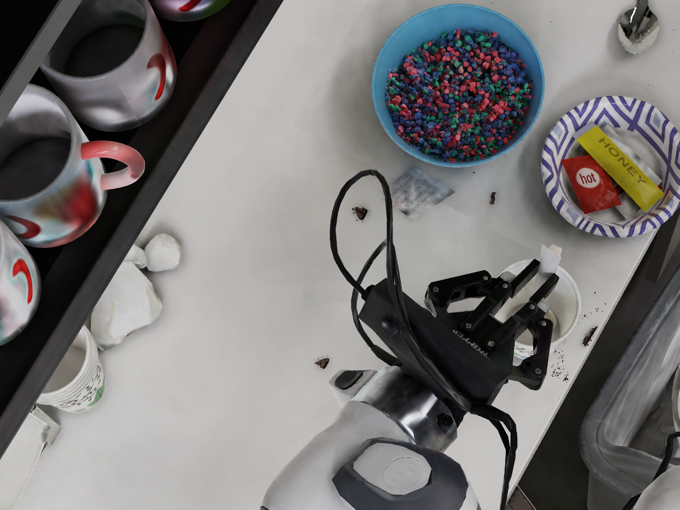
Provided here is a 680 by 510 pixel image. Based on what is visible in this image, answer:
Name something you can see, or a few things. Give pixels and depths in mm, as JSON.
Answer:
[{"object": "blue bowl", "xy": [512, 38], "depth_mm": 1898}, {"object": "metal spoon", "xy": [640, 32], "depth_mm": 1938}, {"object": "yellow packet", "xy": [628, 181], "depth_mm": 1870}]

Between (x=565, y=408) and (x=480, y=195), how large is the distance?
875 millimetres

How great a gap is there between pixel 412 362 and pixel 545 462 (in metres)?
1.204

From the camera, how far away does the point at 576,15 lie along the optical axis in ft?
6.410

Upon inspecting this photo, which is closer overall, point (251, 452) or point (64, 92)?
point (64, 92)

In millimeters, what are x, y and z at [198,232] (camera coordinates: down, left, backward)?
(-23, 146, -1919)

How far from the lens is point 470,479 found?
182.7cm

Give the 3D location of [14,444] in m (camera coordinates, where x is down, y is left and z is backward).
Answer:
(0.179, 0.308, -1.751)

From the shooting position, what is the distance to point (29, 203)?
3.777 feet

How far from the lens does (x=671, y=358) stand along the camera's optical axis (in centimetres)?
236.2

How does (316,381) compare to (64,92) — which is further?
(316,381)

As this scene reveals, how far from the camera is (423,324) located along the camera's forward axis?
4.972 feet

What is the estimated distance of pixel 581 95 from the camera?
1.928 metres

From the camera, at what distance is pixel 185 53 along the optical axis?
4.165 feet

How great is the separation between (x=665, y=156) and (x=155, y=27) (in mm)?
831

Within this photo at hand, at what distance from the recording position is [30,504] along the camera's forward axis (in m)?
1.853

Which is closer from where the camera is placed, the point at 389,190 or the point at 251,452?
the point at 389,190

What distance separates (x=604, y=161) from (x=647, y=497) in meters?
0.568
